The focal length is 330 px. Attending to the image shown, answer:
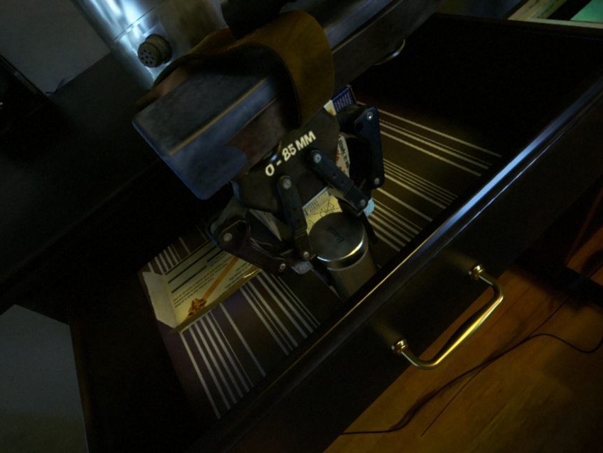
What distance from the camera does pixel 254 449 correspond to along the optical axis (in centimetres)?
22.5

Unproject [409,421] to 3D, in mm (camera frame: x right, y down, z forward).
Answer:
(366, 661, 1131)

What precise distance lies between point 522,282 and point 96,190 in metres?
1.418

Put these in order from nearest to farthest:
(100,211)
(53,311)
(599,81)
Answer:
(599,81)
(100,211)
(53,311)

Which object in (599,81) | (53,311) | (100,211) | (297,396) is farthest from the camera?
(53,311)

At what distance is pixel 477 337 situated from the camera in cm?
121.3

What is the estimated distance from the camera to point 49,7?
0.573m

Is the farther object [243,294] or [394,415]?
[394,415]

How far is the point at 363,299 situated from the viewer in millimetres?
215

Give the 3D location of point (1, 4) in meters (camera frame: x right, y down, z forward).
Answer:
(-0.508, -0.374, 0.537)

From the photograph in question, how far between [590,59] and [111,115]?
55.5cm

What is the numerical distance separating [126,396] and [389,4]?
355 millimetres

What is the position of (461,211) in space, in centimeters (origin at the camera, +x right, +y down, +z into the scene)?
(10.9, -1.0, 22.9)

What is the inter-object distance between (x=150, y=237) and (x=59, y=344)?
70.5cm

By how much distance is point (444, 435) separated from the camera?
3.556ft

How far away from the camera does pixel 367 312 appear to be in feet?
0.714

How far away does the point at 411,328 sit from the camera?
285 millimetres

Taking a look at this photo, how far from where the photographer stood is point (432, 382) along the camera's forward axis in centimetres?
117.8

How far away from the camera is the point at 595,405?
1.011 meters

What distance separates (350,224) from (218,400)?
27.2 cm

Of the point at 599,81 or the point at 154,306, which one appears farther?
the point at 154,306

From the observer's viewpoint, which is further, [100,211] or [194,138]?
[100,211]

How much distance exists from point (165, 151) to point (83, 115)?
534mm
